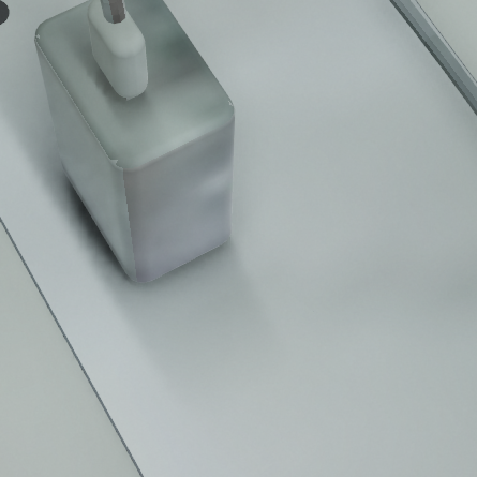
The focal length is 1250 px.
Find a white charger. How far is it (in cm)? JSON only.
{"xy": [139, 118], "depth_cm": 22.0}
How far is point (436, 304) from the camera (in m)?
0.263
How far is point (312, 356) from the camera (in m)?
0.259
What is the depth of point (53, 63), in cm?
22.5
